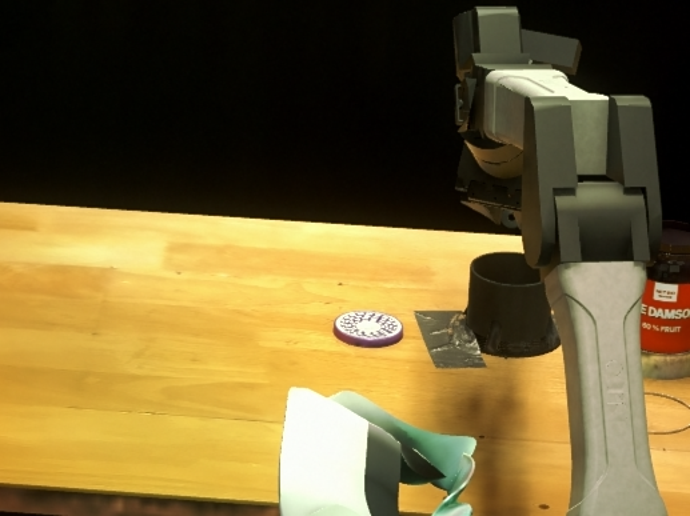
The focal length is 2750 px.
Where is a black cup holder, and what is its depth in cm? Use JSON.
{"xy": [519, 322], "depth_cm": 255.5}
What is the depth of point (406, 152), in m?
3.040
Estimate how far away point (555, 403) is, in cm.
247.1
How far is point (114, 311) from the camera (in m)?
2.607
